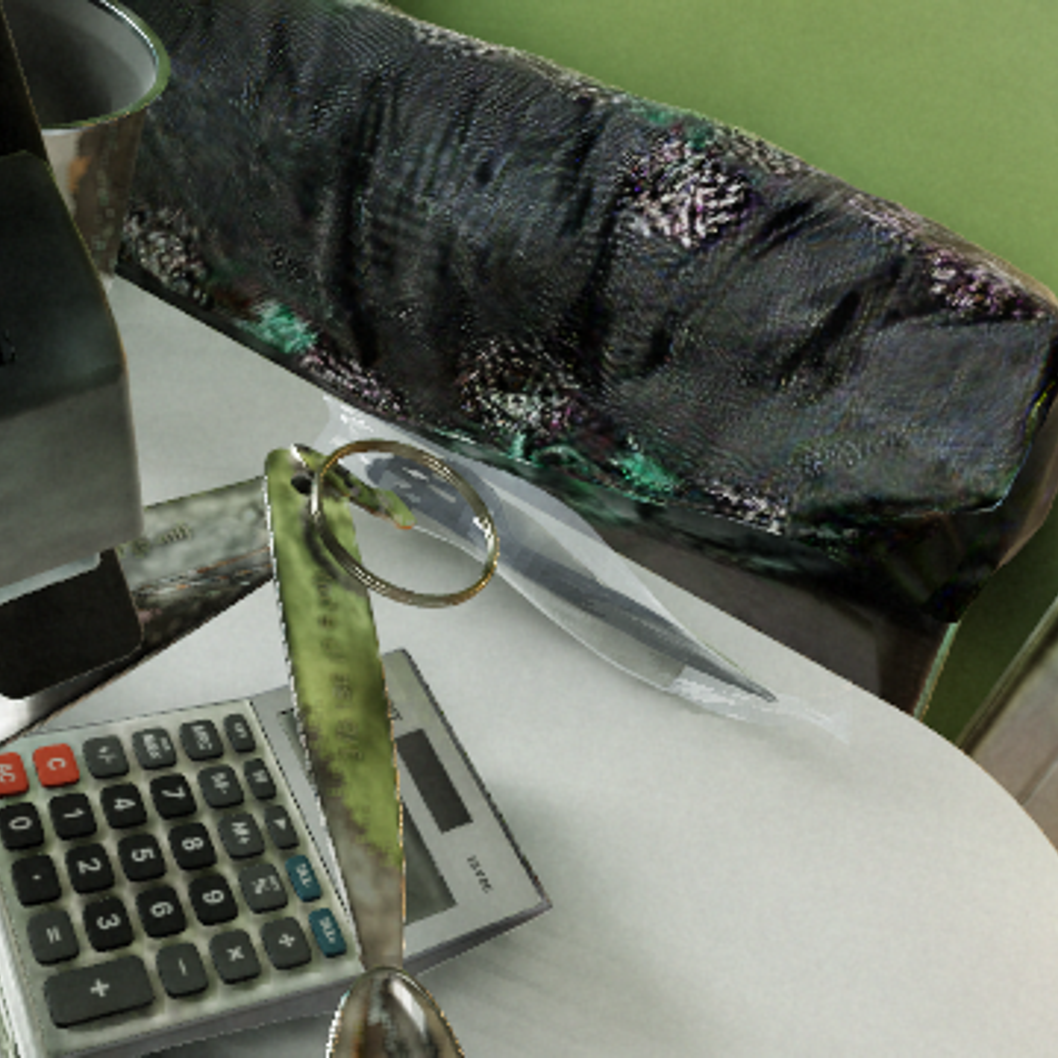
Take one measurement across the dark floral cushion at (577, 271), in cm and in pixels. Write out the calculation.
Actual span ≈ 26.6 cm
Endpoints: (509, 457), (643, 97)
Apparent span = √((643 - 509)² + (457 - 97)²) = 384 px
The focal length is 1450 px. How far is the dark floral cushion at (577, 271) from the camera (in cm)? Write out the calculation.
Depth = focal length × actual span / apparent span = 1450 × 26.6 / 384 = 100.4 cm
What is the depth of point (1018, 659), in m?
1.106
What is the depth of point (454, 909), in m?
0.394
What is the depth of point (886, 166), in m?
1.029
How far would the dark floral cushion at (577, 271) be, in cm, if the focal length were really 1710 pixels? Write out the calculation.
Depth = focal length × actual span / apparent span = 1710 × 26.6 / 384 = 118.5 cm
